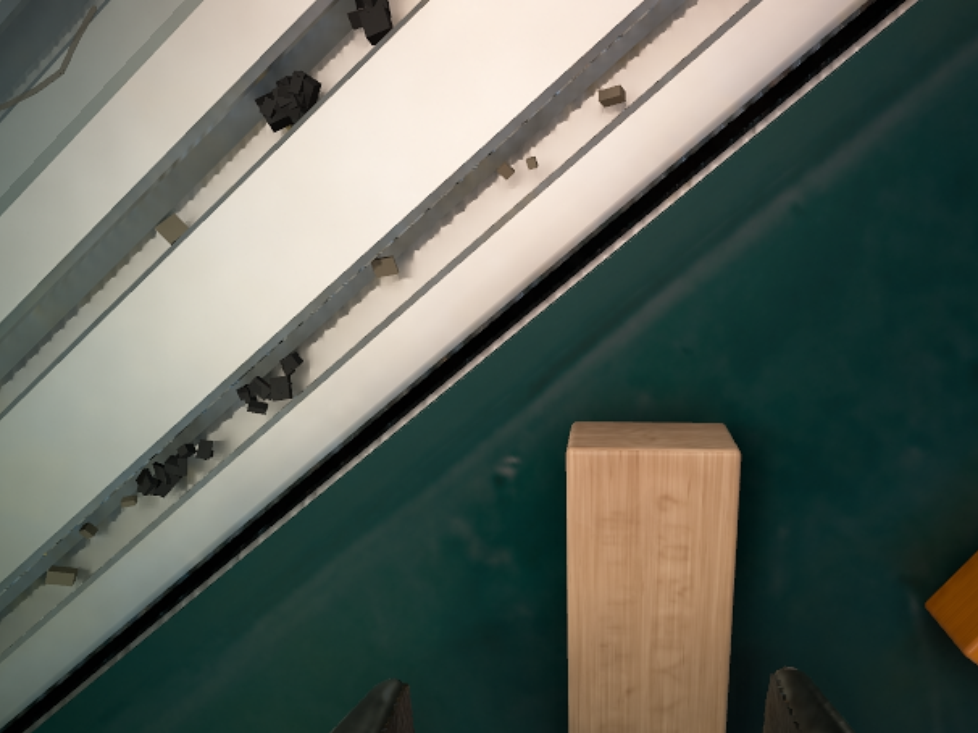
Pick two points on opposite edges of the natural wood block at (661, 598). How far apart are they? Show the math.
Actual size ≈ 2.4 cm
Edges: (568, 598), (732, 598)
Apparent size = 732 - 568 = 164 px
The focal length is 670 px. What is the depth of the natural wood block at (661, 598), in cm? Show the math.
Distance = focal length * actual size / apparent size = 670 * 2.4 / 164 = 9.8 cm
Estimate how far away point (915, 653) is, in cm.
11.5
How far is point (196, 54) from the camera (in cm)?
9.8
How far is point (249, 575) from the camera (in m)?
0.118
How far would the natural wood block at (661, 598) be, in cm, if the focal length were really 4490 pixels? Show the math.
Distance = focal length * actual size / apparent size = 4490 * 2.4 / 164 = 65.7 cm
